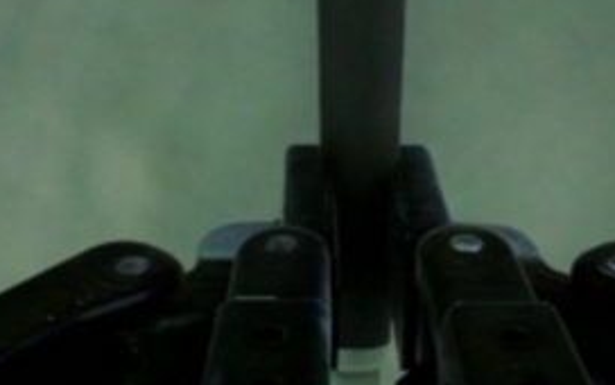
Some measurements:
Depth ordering question: the spot at pixel (274, 21) in front of the spot at pixel (292, 211) relative to the camera? -> no
From where this photo was taken, how far away is the spot at pixel (107, 44) (cm)? -> Roughly 22.6 centimetres.
Quick one: the spot at pixel (593, 195) or the spot at pixel (335, 50), which is farther out from the camera? -> The spot at pixel (593, 195), it's more distant.
I want to know how far the spot at pixel (1, 109) is from the camera. Give it in cm. -> About 22.5 centimetres from the camera.
the depth at the spot at pixel (591, 209) (cm)? -> The spot at pixel (591, 209) sits about 24.1 centimetres away.
